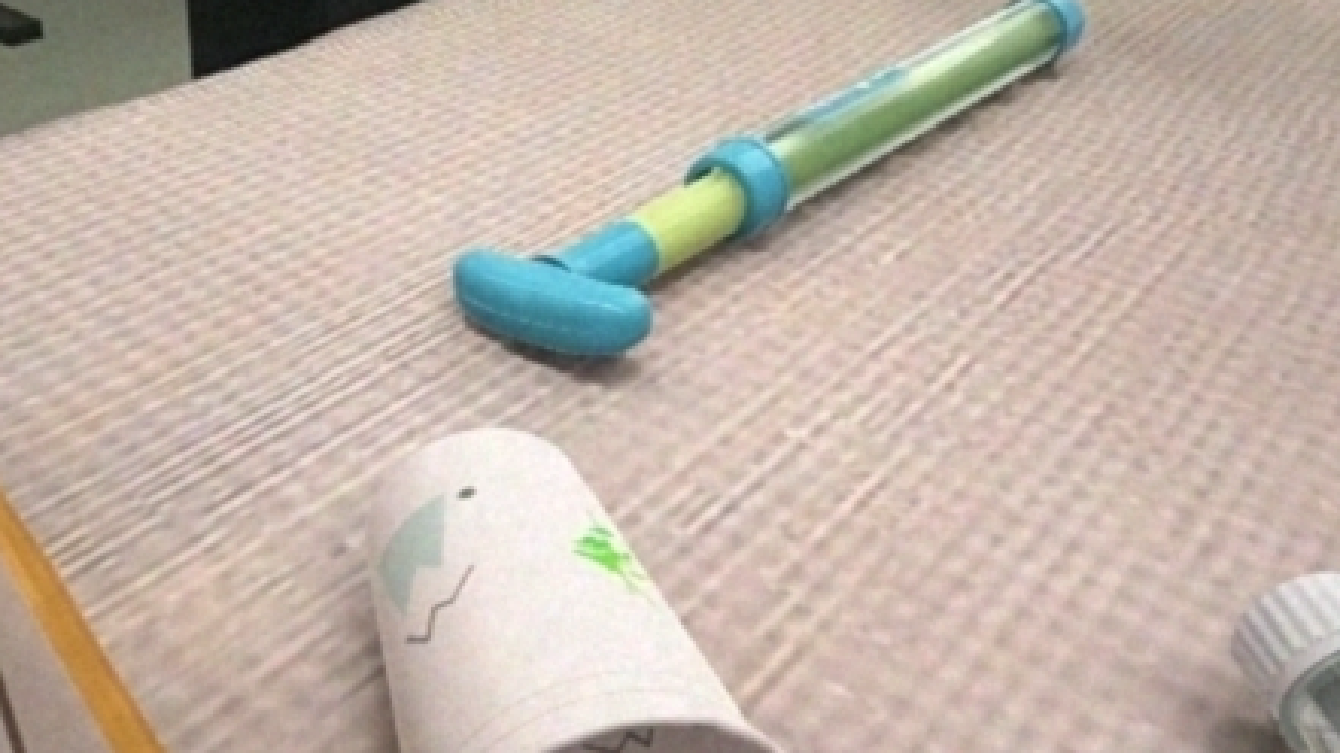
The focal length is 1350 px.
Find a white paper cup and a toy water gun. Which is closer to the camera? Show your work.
White paper cup: pixel (578, 727), depth: about 20.6 cm
Toy water gun: pixel (891, 104), depth: about 52.4 cm
Comparison: 20.6 < 52.4
Closer: white paper cup
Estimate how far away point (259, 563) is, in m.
0.331
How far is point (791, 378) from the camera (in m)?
0.410
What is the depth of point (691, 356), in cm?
41.8
